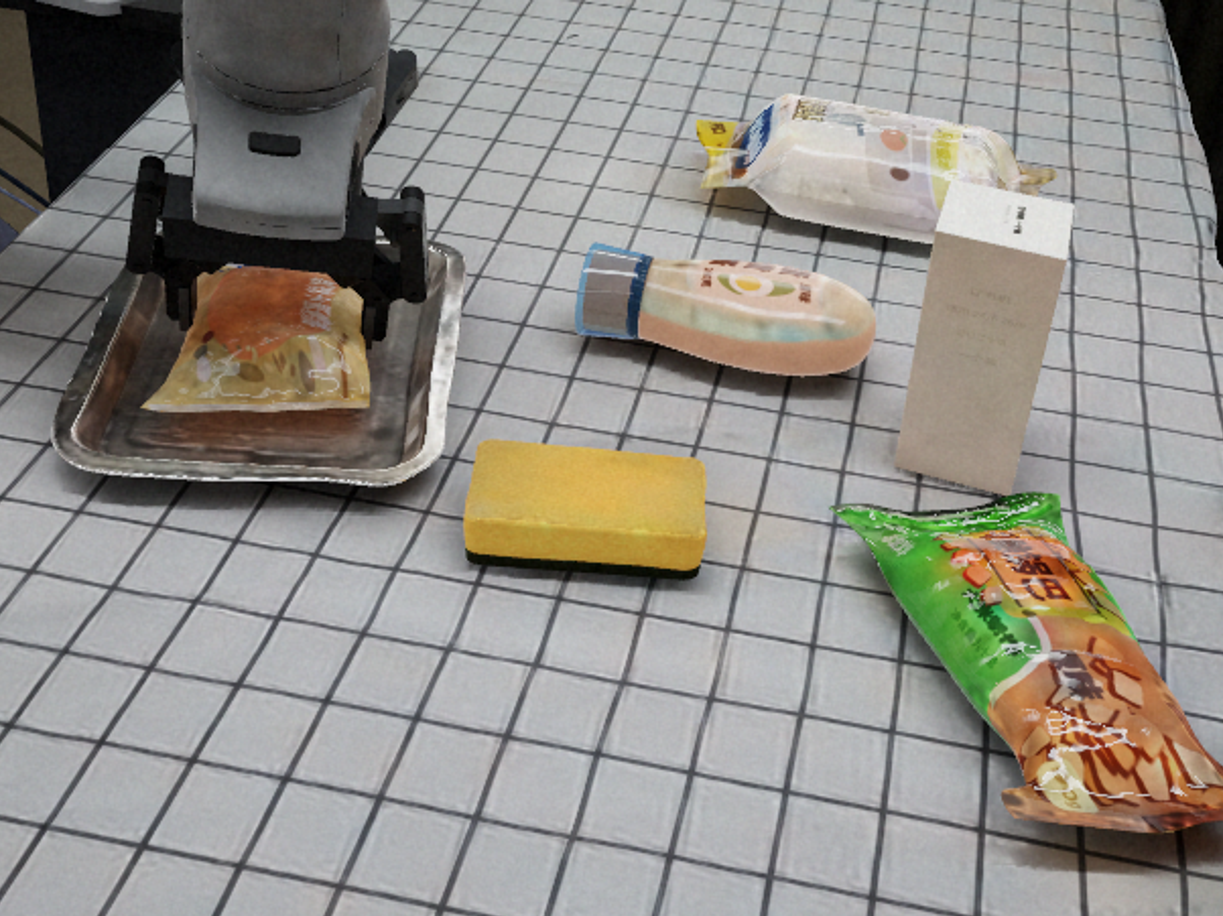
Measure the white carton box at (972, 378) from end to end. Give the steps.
Actual span ≈ 14.3 cm
Edges: (952, 481), (1011, 193)
Apparent span = √((1011 − 952)² + (481 − 193)²) = 294 px
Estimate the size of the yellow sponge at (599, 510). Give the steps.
Actual span ≈ 10.8 cm
Edges: (465, 500), (704, 518)
Apparent span = √((704 − 465)² + (518 − 500)²) = 240 px
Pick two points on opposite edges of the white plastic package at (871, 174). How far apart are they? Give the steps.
Actual span ≈ 8.1 cm
Edges: (862, 231), (883, 109)
Apparent span = √((883 − 862)² + (231 − 109)²) = 124 px
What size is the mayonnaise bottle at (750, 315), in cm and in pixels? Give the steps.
Actual span ≈ 12.6 cm
Edges: (642, 297), (875, 336)
Apparent span = √((875 − 642)² + (336 − 297)²) = 236 px
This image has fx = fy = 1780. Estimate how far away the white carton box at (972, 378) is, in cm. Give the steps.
Distance = focal length × actual span / apparent span = 1780 × 14.3 / 294 = 86.6 cm
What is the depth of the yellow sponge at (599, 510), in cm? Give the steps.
Distance = focal length × actual span / apparent span = 1780 × 10.8 / 240 = 80.1 cm
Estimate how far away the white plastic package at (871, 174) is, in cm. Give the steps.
Distance = focal length × actual span / apparent span = 1780 × 8.1 / 124 = 116.3 cm
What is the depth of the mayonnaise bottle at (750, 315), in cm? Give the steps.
Distance = focal length × actual span / apparent span = 1780 × 12.6 / 236 = 95.0 cm
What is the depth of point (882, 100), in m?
1.30
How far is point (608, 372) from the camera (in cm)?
96.2
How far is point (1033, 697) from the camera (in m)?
0.72
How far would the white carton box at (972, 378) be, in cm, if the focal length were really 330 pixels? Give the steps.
Distance = focal length × actual span / apparent span = 330 × 14.3 / 294 = 16.1 cm
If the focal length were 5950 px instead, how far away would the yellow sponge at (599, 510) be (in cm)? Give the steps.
Distance = focal length × actual span / apparent span = 5950 × 10.8 / 240 = 267.8 cm
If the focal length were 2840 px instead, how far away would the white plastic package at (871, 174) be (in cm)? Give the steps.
Distance = focal length × actual span / apparent span = 2840 × 8.1 / 124 = 185.5 cm
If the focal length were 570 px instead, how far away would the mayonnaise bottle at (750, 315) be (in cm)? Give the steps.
Distance = focal length × actual span / apparent span = 570 × 12.6 / 236 = 30.4 cm
